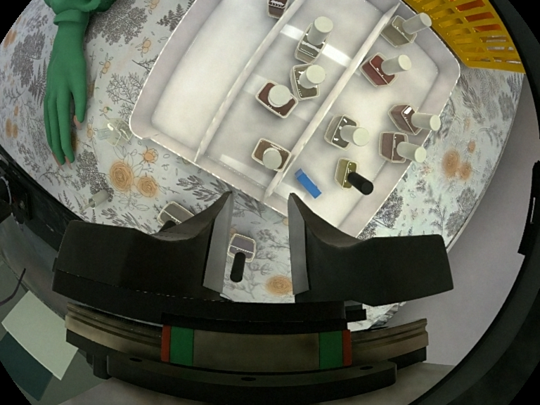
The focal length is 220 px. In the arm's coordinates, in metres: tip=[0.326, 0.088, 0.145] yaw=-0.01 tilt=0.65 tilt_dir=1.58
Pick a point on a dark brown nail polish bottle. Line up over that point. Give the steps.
Dark brown nail polish bottle: at (403, 124)
Where the gripper would land: (262, 163)
Gap right in the image ≈ 0.144 m
Gap up in the image ≈ 0.056 m
Image right, in the arm's axes = (cos(yaw), sin(yaw)) = (cos(-0.01), sin(-0.01)) = (1.000, -0.010)
Image up, in the arm's axes = (-sin(yaw), cos(yaw)) = (0.010, 1.000)
Move = gap right × image right + gap up × image up = 0.144 × (1.000, -0.010) + 0.056 × (0.010, 1.000) = (0.145, 0.055) m
New position = tip + move = (0.326, 0.088) + (0.145, 0.055) = (0.471, 0.143) m
Length of the move = √(0.145² + 0.055²) = 0.155 m
Lined up to begin with (within 0.02 m)? 0.155 ≥ 0.02, so no
